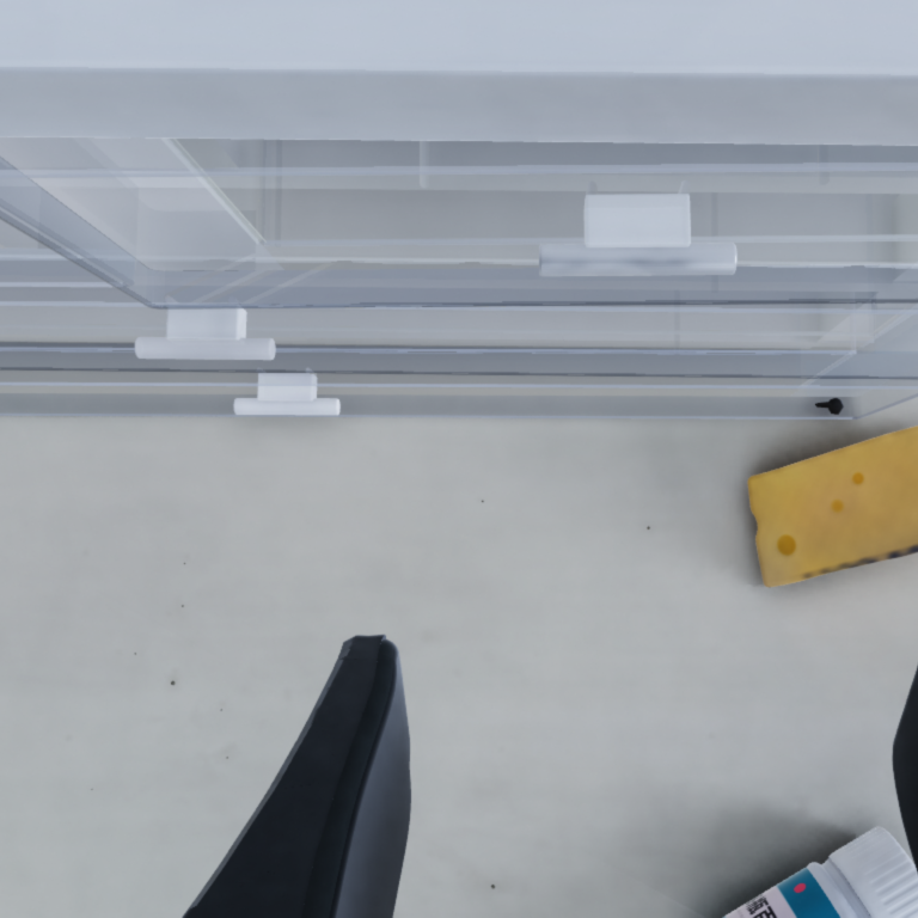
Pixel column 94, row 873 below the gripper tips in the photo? yes
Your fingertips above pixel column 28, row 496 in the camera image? no
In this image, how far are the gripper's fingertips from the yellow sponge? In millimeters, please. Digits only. 205
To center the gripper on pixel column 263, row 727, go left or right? left
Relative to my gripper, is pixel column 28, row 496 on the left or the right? left
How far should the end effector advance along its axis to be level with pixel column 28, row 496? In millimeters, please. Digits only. 177
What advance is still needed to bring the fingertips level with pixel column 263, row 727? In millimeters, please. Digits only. 129
